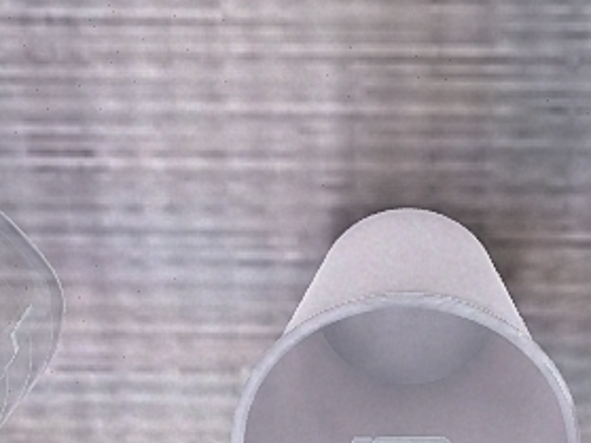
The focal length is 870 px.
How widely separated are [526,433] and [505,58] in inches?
3.74

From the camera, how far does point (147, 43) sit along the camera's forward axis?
0.233 m

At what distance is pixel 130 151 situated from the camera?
9.55 inches

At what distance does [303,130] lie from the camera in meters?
0.234

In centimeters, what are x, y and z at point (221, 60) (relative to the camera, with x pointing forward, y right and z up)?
(23.2, -1.9, 4.1)

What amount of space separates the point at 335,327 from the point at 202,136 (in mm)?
63

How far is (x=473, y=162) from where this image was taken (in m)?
0.231

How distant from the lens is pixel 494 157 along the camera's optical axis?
0.230 metres

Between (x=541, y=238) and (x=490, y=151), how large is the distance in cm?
2.9

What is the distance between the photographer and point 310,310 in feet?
0.576

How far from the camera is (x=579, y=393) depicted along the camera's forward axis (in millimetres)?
249

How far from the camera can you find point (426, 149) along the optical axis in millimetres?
232

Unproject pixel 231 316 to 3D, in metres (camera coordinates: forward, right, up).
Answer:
(0.254, -0.018, -0.027)

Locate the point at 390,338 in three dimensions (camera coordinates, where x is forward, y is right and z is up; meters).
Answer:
(0.241, 0.027, -0.032)

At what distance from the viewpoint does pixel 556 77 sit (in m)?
0.221
